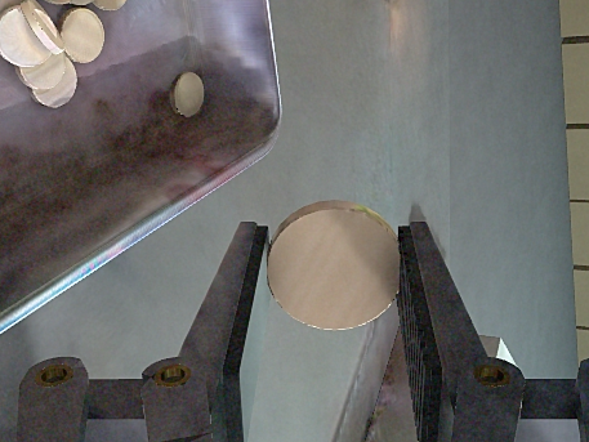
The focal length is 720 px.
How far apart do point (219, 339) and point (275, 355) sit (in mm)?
1694

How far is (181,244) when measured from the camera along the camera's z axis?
1.465m

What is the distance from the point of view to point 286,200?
181.0cm

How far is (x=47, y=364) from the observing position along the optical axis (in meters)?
0.123

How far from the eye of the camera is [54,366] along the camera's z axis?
12.3 centimetres

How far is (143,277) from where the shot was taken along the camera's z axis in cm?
137.6

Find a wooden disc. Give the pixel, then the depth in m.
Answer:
(338, 253), 0.178 m

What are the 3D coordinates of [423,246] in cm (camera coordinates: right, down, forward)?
(3.1, 0.6, 17.0)

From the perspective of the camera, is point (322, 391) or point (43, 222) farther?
point (322, 391)

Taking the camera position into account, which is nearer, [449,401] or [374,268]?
[449,401]

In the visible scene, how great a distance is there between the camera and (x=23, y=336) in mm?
1149

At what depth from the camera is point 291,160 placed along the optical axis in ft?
5.975

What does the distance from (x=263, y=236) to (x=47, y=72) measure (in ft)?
1.064

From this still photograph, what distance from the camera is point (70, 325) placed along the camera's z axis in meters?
1.228

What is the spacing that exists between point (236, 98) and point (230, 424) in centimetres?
46.9

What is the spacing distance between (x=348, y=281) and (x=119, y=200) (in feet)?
1.095

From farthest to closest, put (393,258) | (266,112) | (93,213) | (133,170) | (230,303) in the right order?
(266,112)
(133,170)
(93,213)
(393,258)
(230,303)

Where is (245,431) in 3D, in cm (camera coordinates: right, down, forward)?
(-0.9, 4.0, 13.8)
